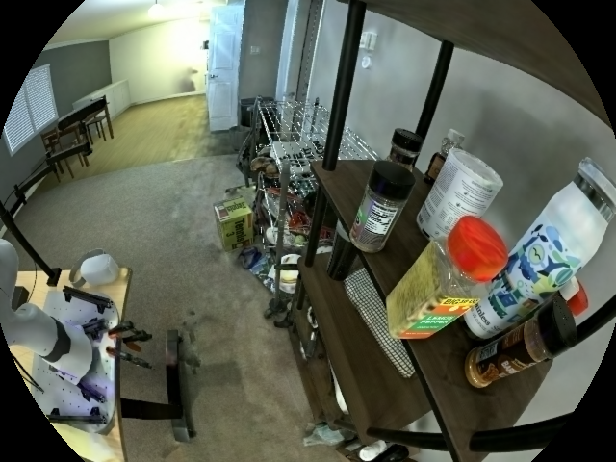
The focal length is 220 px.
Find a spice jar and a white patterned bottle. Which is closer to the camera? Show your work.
Spice jar: at (369, 218), depth ≈ 26.6 cm
White patterned bottle: at (551, 242), depth ≈ 11.3 cm
Depths: 11.3 < 26.6
Answer: white patterned bottle
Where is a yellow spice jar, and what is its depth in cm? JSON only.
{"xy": [451, 296], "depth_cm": 14.2}
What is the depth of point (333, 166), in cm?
43.9
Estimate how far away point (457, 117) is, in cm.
45.6
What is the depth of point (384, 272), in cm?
28.2
